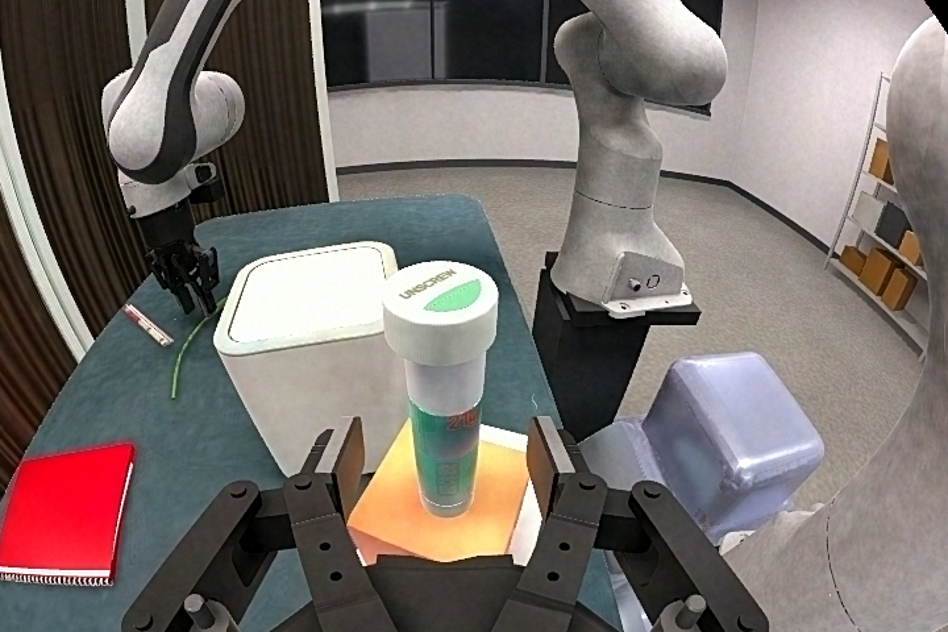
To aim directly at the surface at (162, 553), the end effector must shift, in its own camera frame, down.
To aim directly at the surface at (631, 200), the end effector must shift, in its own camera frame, up.
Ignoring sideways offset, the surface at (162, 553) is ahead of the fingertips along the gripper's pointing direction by 2.6 inches.
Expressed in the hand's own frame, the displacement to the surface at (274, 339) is 4.3 inches to the left, 0.2 inches up and 4.2 inches forward.
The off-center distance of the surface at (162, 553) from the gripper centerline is 10.1 inches to the left.
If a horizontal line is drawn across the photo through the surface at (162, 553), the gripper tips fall above it.
